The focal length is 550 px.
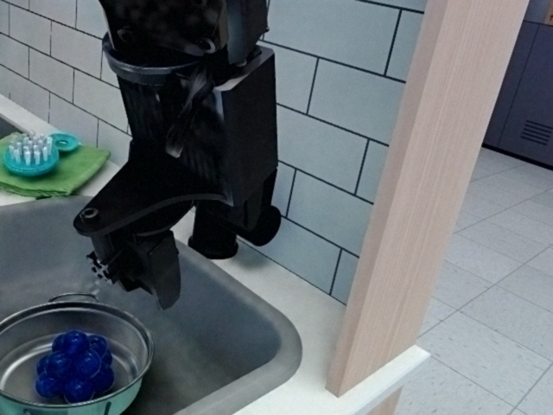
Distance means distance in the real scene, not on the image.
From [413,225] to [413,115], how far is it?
0.201ft

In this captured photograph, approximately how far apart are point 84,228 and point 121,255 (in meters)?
0.021

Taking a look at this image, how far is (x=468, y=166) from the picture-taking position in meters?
0.287

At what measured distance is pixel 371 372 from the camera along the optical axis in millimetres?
300

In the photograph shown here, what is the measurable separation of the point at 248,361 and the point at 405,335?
0.317ft

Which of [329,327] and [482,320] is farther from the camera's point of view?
[482,320]

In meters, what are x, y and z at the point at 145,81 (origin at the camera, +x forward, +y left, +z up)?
(0.170, 0.040, 0.039)

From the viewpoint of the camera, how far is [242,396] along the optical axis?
10.29 inches

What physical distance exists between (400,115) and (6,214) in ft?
0.960

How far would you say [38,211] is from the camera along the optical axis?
0.405 m

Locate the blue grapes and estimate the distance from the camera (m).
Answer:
[92, 360], 0.327 m

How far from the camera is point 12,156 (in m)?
0.434

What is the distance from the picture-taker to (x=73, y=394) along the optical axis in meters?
0.321

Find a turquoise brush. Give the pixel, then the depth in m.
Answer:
(34, 163), 0.437 m

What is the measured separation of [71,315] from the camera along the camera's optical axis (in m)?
0.372

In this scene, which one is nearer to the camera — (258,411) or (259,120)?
(259,120)

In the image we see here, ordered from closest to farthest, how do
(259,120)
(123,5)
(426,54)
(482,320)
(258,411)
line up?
(123,5) < (259,120) < (426,54) < (258,411) < (482,320)

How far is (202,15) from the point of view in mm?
145

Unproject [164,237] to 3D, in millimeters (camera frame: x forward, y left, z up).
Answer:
(200, 40, -11)
